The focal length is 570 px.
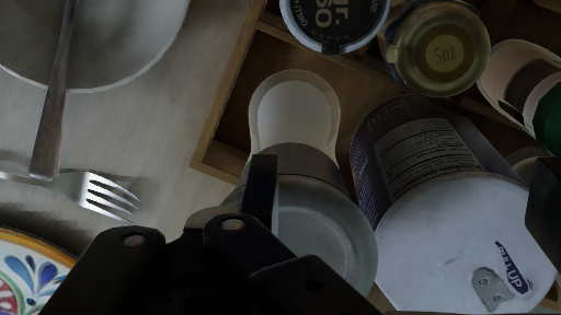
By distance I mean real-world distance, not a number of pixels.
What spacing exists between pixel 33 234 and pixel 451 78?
324 millimetres

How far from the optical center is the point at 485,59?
0.29 meters

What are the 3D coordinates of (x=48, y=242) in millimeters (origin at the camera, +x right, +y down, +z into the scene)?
(-169, 62, 418)

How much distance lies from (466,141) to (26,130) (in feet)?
0.97

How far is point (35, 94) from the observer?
39.3cm

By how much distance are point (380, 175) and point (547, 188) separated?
14.5 cm

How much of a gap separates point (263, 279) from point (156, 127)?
12.70 inches

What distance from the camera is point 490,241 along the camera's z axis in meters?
0.25

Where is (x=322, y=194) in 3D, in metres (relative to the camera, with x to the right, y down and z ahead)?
(0.014, 0.012, 0.194)

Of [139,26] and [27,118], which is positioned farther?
[27,118]

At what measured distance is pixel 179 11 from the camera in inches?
12.59

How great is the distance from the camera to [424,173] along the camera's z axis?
0.26 metres

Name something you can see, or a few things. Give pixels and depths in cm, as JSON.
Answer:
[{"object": "white grinder", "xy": [271, 115], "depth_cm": 30.9}, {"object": "fork", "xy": [65, 183], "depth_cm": 41.2}, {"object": "spoon", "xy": [49, 170], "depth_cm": 33.2}]

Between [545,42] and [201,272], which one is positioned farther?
[545,42]

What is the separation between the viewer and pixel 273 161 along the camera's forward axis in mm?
148

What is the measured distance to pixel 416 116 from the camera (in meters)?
0.33

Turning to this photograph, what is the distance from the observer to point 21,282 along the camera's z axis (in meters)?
0.44

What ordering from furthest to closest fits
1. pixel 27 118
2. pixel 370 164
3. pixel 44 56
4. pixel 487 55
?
pixel 27 118 → pixel 44 56 → pixel 370 164 → pixel 487 55
